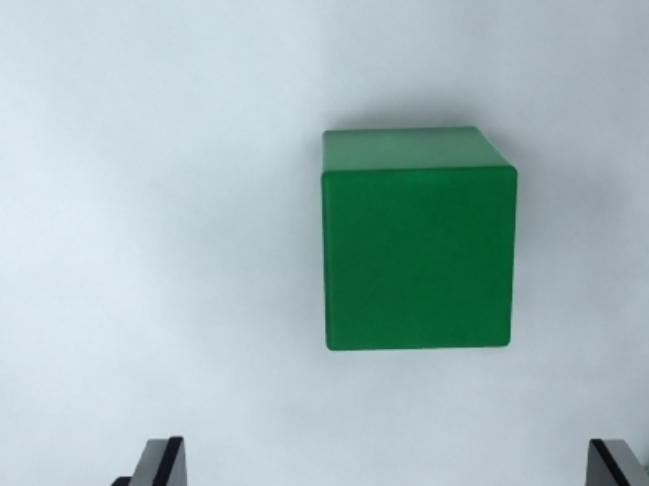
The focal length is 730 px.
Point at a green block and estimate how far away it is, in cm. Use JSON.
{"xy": [401, 194], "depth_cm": 18.1}
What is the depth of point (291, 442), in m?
0.258
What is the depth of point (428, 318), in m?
0.190
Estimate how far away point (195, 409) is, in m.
0.255
